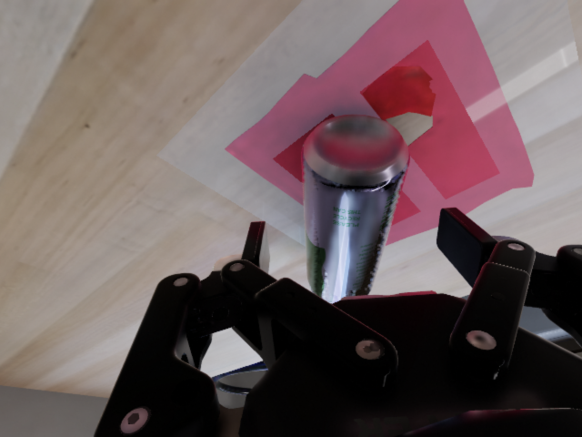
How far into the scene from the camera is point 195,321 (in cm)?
10.8

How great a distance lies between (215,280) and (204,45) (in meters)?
0.102

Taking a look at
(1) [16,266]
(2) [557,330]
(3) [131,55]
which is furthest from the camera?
(2) [557,330]

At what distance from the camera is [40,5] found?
128 mm

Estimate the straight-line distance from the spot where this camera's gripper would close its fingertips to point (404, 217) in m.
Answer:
0.086

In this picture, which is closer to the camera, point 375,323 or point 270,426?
point 270,426

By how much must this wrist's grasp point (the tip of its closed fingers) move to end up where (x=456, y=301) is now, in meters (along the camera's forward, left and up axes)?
(-0.077, -0.017, -0.023)

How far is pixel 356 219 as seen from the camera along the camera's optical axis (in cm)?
15.3

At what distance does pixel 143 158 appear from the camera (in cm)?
18.9

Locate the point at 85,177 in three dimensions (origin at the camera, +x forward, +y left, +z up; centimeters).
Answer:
(20.0, 12.7, 2.5)

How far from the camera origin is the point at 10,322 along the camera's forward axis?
0.372m

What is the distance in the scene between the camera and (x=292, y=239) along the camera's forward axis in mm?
257

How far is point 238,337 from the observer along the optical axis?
430 mm

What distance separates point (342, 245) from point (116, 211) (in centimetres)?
16.1

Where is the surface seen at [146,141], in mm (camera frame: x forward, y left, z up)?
(180, 81, 43)

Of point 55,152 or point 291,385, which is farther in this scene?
point 55,152

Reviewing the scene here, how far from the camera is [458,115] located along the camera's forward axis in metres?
0.169

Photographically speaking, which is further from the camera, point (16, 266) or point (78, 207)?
point (16, 266)

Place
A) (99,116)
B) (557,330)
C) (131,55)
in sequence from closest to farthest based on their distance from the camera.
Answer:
(131,55) < (99,116) < (557,330)

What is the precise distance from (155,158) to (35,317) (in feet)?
1.004

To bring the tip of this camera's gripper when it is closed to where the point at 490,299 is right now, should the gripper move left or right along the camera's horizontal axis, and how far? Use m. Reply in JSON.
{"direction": "right", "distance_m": 0.021}

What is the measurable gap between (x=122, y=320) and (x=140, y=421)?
1.184 ft

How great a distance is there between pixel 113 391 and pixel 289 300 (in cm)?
4.5

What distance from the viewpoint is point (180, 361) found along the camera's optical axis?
76mm

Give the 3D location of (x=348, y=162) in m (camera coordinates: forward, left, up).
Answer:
(0.153, -0.028, 0.027)

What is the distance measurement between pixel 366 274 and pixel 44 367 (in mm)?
576

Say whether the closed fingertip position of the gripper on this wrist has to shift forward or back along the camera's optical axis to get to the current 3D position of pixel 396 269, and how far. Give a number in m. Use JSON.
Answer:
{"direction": "forward", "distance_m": 0.128}
